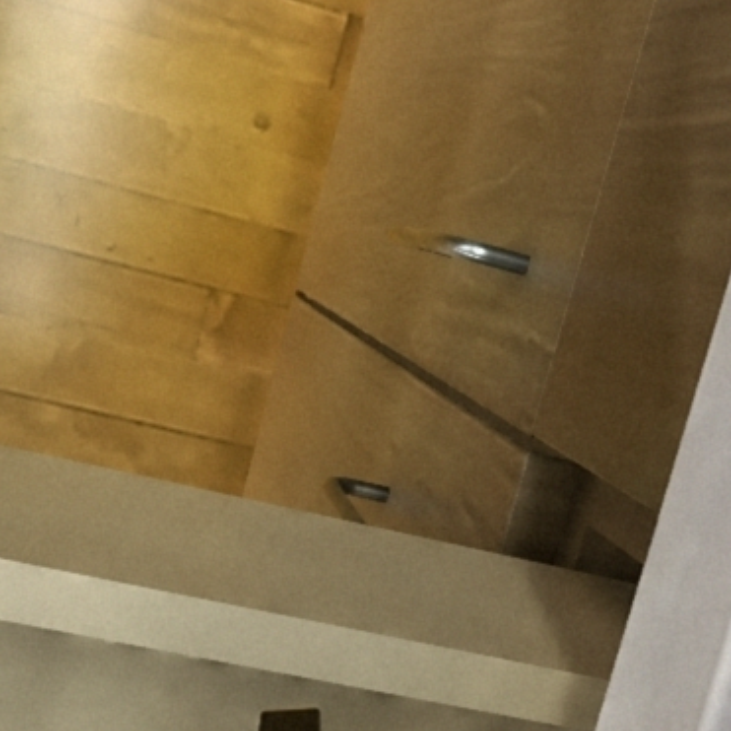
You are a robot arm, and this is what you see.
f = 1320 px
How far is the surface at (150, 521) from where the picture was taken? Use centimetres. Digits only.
31.2

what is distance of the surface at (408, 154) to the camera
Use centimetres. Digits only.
68.1

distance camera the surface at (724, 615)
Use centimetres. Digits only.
21.0

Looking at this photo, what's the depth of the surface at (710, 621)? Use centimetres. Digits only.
21.4

